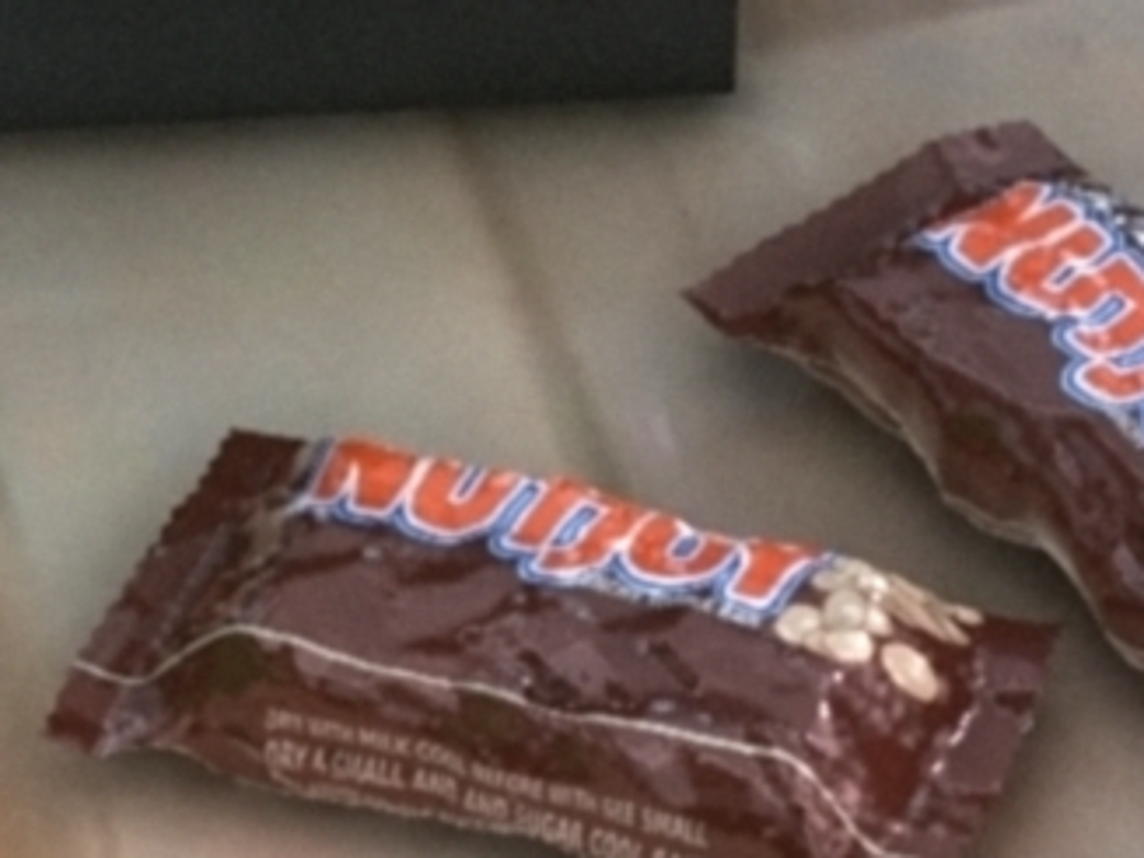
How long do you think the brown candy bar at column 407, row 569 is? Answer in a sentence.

Tip to tip, the brown candy bar at column 407, row 569 measures about 8 cm.

